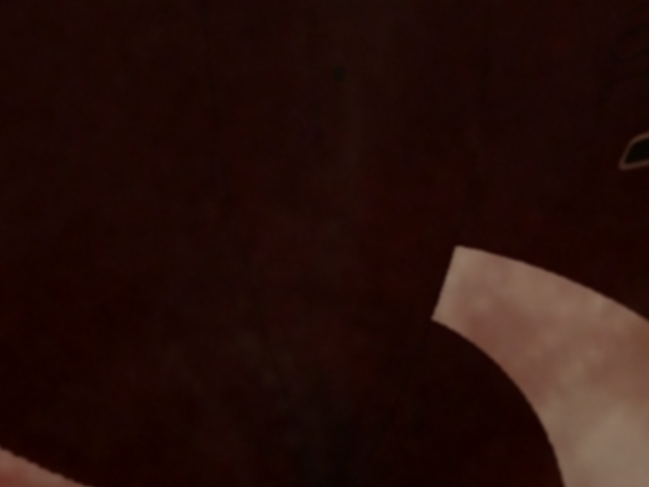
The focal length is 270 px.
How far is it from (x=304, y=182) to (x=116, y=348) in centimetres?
8.9

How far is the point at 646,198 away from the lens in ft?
0.182

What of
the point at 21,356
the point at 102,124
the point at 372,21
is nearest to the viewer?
the point at 21,356

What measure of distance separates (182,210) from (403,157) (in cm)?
9.2

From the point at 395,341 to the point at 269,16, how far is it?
142mm

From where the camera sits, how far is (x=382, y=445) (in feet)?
0.284

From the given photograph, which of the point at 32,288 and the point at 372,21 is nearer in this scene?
the point at 32,288

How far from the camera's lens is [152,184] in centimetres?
9.1

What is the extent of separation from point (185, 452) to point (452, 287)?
0.281 ft

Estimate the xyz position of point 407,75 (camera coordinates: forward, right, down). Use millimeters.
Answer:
(107, 33, -71)

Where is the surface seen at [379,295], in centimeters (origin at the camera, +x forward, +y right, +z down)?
(10.8, 2.0, 1.8)

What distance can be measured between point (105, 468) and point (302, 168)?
0.109 metres

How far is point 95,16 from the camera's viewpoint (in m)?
0.073

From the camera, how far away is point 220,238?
10.6 cm

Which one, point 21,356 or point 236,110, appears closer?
point 21,356

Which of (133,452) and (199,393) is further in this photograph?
(199,393)

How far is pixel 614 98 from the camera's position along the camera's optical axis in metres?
0.063

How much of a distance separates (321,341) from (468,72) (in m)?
0.112

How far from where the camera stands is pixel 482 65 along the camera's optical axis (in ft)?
0.294

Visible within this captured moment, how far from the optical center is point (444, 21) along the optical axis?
9.4 cm

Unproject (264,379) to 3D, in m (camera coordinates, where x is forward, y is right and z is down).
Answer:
(0.096, -0.022, 0.044)

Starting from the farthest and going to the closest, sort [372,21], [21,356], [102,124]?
[372,21]
[102,124]
[21,356]

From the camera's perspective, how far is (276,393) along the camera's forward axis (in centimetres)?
9.5
